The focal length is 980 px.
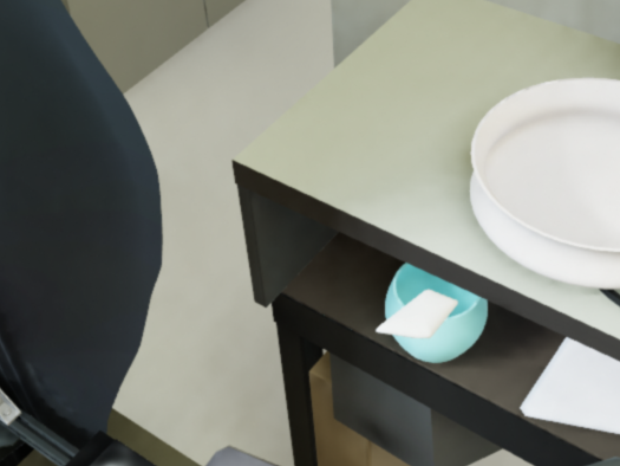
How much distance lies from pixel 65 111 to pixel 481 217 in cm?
35.7

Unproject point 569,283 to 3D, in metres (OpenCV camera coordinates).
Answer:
(0.212, 0.041, 0.801)

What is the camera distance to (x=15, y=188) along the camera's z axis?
80.4 cm

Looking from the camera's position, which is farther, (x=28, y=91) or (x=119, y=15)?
(x=119, y=15)

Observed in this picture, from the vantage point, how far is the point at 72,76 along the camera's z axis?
71.0 centimetres

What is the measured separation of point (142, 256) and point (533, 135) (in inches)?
15.19

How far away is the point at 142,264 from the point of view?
860 mm

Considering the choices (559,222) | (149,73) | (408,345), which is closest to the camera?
(559,222)

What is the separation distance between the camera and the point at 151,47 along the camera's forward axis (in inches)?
102.66

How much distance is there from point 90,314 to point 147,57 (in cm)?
180.0

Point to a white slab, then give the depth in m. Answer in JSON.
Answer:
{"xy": [429, 303], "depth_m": 0.796}

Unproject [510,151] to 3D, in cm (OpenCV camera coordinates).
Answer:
(18.9, -7.6, 92.7)

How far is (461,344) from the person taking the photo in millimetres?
992

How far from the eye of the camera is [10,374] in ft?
3.47

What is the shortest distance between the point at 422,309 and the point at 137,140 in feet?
0.86

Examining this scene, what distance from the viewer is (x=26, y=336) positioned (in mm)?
936

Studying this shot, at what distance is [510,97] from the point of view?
89.8 cm
